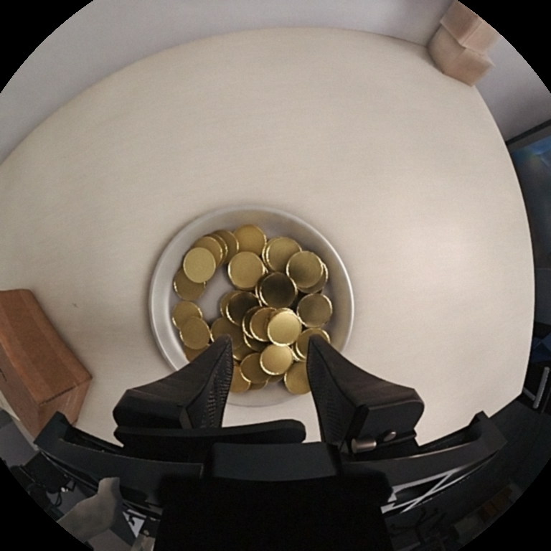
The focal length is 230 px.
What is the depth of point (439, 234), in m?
0.216
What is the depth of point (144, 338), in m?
0.223
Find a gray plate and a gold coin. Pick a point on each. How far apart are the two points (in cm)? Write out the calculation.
Gray plate: at (166, 328), depth ≈ 21.5 cm
Gold coin: at (277, 297), depth ≈ 20.8 cm
Gap across the image ≈ 12.1 cm
Depth gap = 21.5 - 20.8 = 0.7 cm
Straight-line distance = √(gap across the image² + depth gap²) = √(12.1² + 0.7²) = 12.1 cm
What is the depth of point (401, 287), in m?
0.220
